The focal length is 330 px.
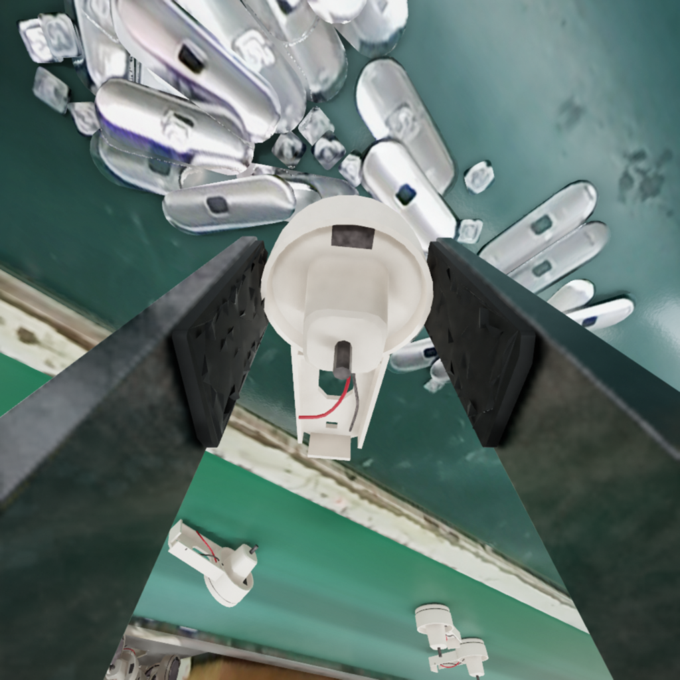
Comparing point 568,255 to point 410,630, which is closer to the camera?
point 568,255

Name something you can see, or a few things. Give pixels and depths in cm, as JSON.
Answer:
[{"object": "oval cover", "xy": [212, 206], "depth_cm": 12.8}, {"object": "housing", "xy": [369, 297], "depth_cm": 7.0}]

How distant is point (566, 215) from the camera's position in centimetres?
13.6

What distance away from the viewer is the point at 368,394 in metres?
0.12

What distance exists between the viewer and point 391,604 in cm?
40.7

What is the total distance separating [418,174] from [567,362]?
0.361 feet

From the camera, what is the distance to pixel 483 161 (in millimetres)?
126

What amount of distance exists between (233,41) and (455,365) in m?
0.12

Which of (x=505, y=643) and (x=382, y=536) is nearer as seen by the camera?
(x=382, y=536)

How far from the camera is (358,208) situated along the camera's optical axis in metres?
0.07

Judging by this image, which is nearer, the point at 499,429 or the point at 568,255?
the point at 499,429

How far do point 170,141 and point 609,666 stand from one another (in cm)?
15.7

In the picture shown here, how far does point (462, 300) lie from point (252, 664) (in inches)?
28.28

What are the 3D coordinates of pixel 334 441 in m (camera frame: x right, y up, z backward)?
(-0.002, -0.041, -0.131)

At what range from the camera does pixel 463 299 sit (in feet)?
0.20

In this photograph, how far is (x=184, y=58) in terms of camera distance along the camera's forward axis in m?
0.10

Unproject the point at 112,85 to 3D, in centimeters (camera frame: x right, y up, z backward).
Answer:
(-7.6, 8.5, -10.9)

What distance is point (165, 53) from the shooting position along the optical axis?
3.91 inches
